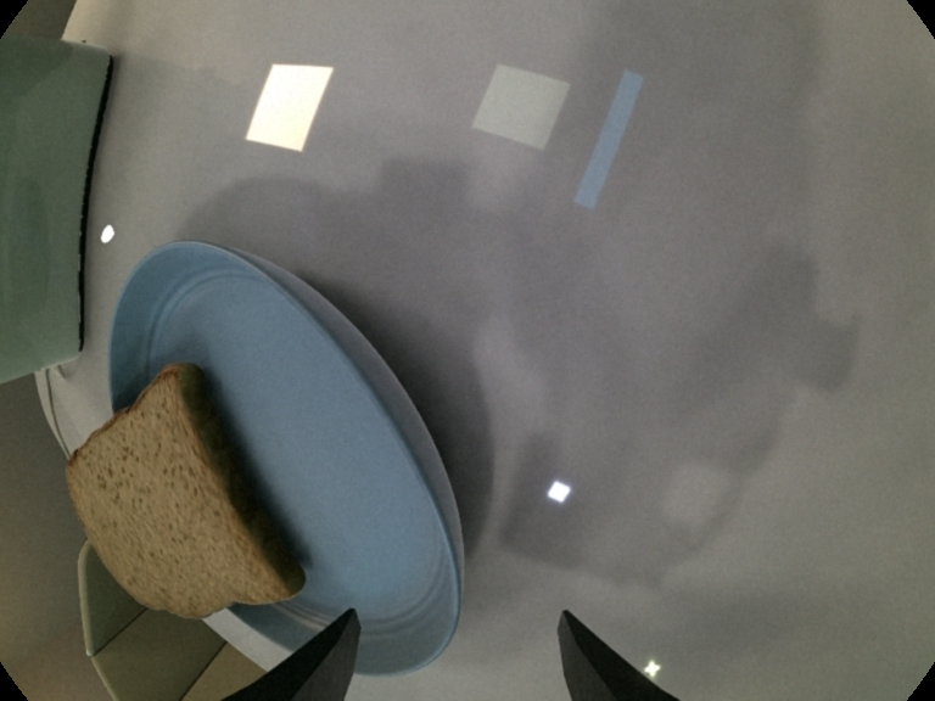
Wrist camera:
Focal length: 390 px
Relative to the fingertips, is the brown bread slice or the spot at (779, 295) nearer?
The spot at (779, 295)
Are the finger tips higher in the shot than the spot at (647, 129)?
No
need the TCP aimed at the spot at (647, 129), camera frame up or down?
Up
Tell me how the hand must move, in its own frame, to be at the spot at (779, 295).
Right 9.2 centimeters, up 8.7 centimeters and forward 2.1 centimeters
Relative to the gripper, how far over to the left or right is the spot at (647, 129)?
Right 5.2 centimeters
